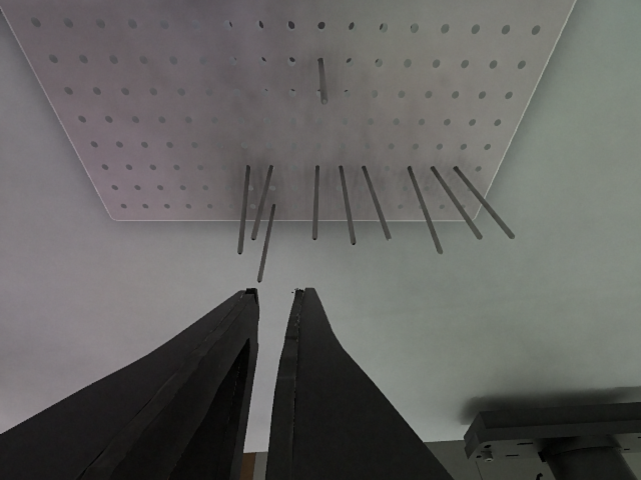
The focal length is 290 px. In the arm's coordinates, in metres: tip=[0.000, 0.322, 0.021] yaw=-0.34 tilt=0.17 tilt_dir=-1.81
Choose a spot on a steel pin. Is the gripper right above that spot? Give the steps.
Steel pin: pixel (262, 268)
Going straight down, the gripper lands at: (290, 197)
Error right in the image ≈ -0.007 m
Error up in the image ≈ -0.004 m
Image right, in the arm's axes = (cos(yaw), sin(yaw)) = (cos(-0.34), sin(-0.34)) = (0.943, -0.333)
Image up, in the arm's axes = (-sin(yaw), cos(yaw)) = (0.333, 0.943)
Move = error right * image right + error up * image up = -0.007 * (0.943, -0.333) + (-0.004) * (0.333, 0.943) = (-0.008, -0.001) m
Target = tip + move = (0.000, 0.322) + (-0.008, -0.001) = (-0.008, 0.321) m
Distance to move = sqrt((-0.008)^2 + (-0.001)^2) = 0.008 m
Lined up (within 0.02 m)? 0.008 < 0.02, so yes
